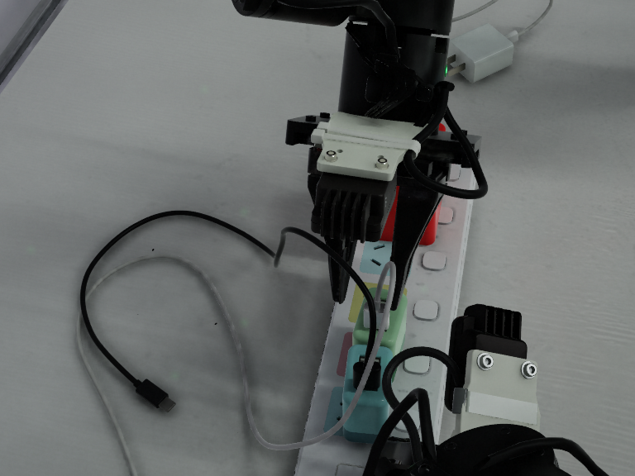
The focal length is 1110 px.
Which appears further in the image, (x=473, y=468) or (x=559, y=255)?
(x=559, y=255)

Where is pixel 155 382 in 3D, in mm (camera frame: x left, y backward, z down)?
(106, -719, 94)

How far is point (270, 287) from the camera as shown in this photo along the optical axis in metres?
0.767

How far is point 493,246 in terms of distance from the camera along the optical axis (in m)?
0.783

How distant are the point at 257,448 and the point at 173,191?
23.3 centimetres

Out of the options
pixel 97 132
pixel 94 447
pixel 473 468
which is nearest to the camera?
pixel 473 468

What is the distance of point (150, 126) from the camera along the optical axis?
34.64 inches

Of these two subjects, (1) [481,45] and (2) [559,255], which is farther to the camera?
(1) [481,45]

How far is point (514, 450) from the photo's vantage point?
43.4 centimetres

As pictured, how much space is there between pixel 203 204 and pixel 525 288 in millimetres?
243

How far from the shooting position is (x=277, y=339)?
2.420ft

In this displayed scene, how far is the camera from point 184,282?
773 millimetres

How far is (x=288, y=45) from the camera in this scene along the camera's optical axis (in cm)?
94.0

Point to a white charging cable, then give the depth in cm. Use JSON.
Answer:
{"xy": [385, 271], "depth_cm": 60.9}

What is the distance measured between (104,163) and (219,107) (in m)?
0.104

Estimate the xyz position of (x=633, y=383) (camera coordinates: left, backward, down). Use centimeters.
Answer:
(-20.1, -70.4, 9.2)

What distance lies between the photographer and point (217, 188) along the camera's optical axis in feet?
2.730

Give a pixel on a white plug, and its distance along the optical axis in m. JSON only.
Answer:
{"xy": [480, 55], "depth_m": 0.884}

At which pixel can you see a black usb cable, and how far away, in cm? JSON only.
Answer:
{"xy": [143, 391], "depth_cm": 70.5}

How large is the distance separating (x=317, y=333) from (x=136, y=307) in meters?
0.128
